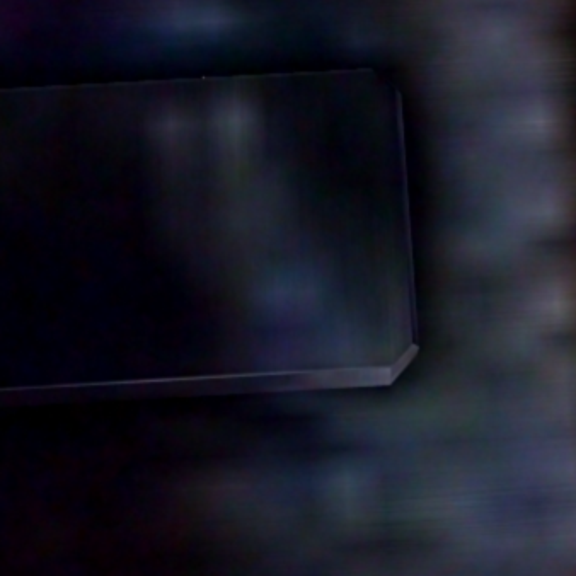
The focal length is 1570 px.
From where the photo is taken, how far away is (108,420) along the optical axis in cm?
10.7

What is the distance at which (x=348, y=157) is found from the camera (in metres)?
0.106

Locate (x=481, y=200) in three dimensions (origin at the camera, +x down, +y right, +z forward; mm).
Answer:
(-6, 14, 110)

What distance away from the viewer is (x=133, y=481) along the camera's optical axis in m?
0.106

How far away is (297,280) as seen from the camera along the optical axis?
0.343ft

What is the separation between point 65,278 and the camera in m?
0.105

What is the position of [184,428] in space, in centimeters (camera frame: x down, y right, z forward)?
(1.0, -0.7, 10.7)

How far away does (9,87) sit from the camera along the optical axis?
0.373 feet

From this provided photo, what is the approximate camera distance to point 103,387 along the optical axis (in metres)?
0.104

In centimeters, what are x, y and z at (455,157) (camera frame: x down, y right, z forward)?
(-0.9, 1.2, 11.1)

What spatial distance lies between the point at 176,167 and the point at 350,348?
0.017m

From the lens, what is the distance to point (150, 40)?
0.114 m

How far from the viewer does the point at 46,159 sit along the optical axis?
4.22 inches
